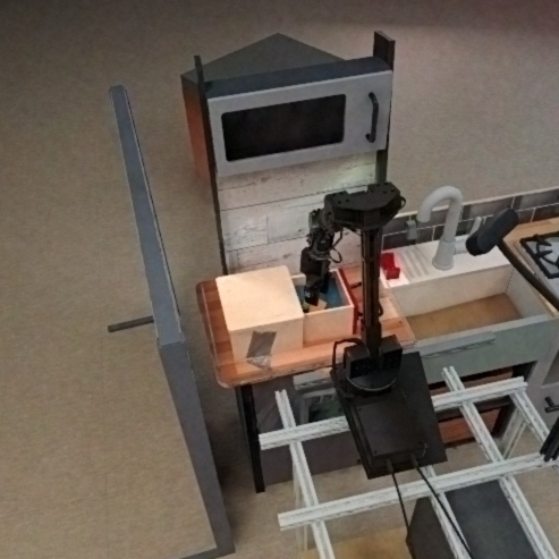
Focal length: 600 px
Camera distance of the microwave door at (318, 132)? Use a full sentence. The distance from the camera to the microwave door at (318, 132) is 1.07 meters.
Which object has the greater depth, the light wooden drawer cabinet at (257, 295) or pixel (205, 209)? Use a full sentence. When the light wooden drawer cabinet at (257, 295) and pixel (205, 209) are compared by camera distance, the farther is pixel (205, 209).
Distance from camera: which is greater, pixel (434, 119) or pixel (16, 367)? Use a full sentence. As for pixel (434, 119) and pixel (16, 367), the farther away is pixel (434, 119).
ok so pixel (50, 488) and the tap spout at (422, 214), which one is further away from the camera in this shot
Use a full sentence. Depth comparison of pixel (50, 488) and the tap spout at (422, 214): the farther is pixel (50, 488).
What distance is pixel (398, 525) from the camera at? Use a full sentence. Pixel (398, 525) sits 1.48 meters from the camera.
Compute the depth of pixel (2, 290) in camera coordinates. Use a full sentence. From the viewpoint of this photo, pixel (2, 290) is 2.15 meters away.
